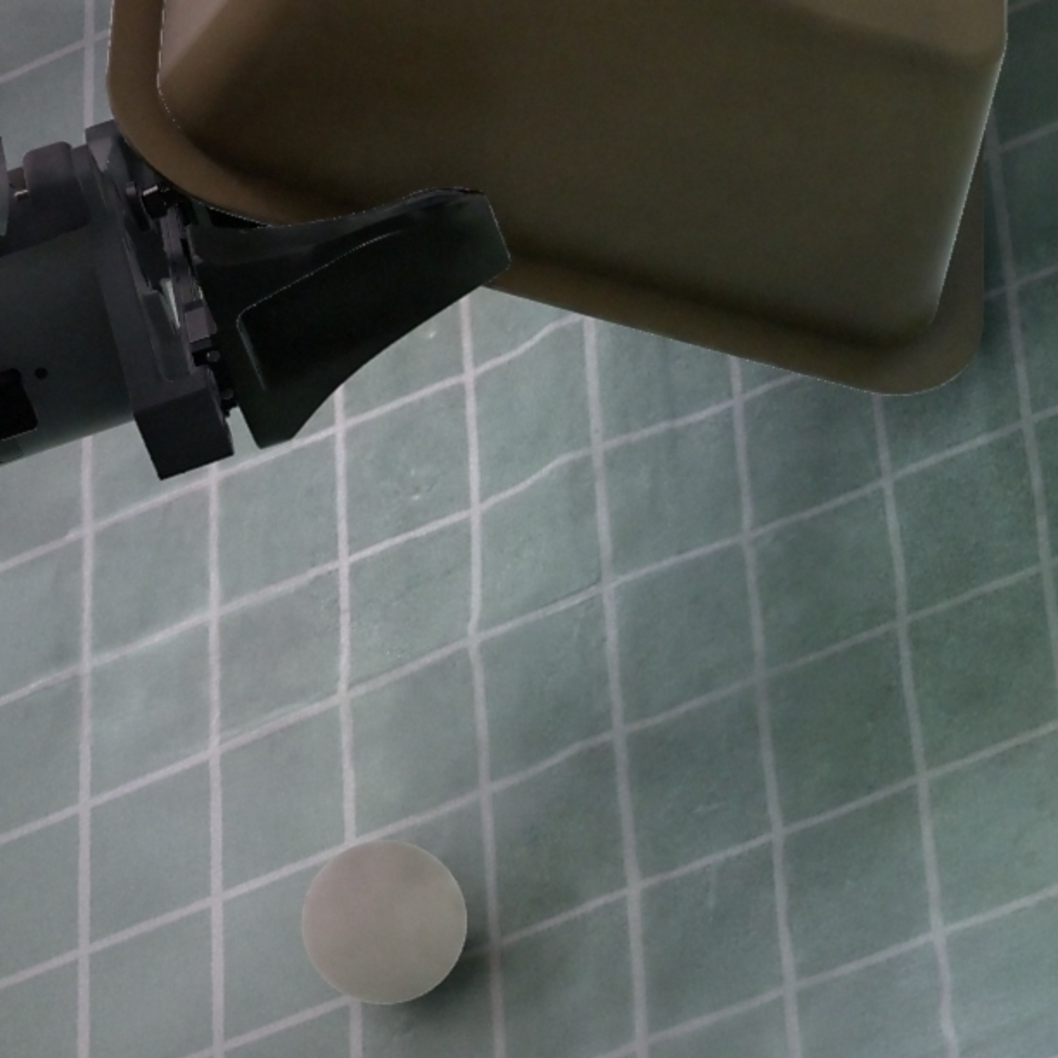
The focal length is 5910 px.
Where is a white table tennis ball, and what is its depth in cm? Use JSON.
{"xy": [415, 918], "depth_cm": 143.1}
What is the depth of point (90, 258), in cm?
139.1
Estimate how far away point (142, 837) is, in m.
1.534
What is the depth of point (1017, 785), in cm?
141.1
